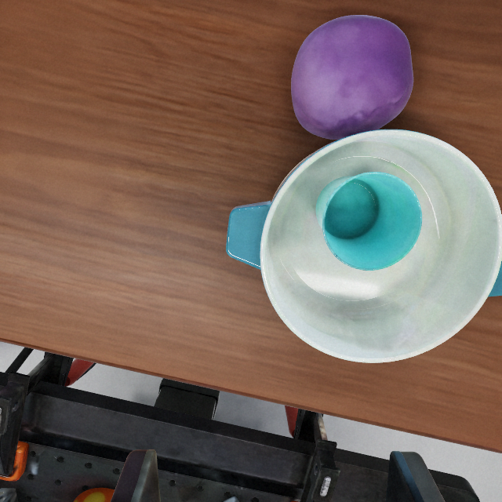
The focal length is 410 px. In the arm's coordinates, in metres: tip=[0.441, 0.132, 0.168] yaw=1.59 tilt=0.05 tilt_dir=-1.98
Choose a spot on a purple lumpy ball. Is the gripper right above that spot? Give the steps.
Purple lumpy ball: at (369, 68)
Where the gripper would land: (269, 280)
Offset right in the picture ≈ 0.045 m
Offset up in the picture ≈ 0.124 m
Picture right, in the arm's axes = (cos(yaw), sin(yaw)) = (cos(1.59), sin(1.59)) = (-0.019, 1.000)
Picture up, in the arm's axes = (-sin(yaw), cos(yaw)) = (-1.000, -0.019)
Move = offset right × picture right + offset up × picture up = 0.045 × (-0.019, 1.000) + 0.124 × (-1.000, -0.019) = (-0.125, 0.043) m
Goal = tip + move = (0.441, 0.132) + (-0.125, 0.043) = (0.316, 0.175) m
Length of the move = √((-0.125)² + 0.043²) = 0.132 m
Lined up (within 0.02 m)? 0.132 ≥ 0.02, so no
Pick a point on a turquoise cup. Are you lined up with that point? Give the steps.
Turquoise cup: at (370, 218)
Where the gripper would land: (269, 280)
Offset right in the picture ≈ 0.064 m
Offset up in the picture ≈ 0.045 m
Picture right, in the arm's axes = (cos(yaw), sin(yaw)) = (cos(1.59), sin(1.59)) = (-0.019, 1.000)
Picture up, in the arm's axes = (-sin(yaw), cos(yaw)) = (-1.000, -0.019)
Move = offset right × picture right + offset up × picture up = 0.064 × (-0.019, 1.000) + 0.045 × (-1.000, -0.019) = (-0.046, 0.063) m
Goal = tip + move = (0.441, 0.132) + (-0.046, 0.063) = (0.395, 0.195) m
Length of the move = √((-0.046)² + 0.063²) = 0.078 m
Lined up (within 0.02 m)? 0.078 ≥ 0.02, so no
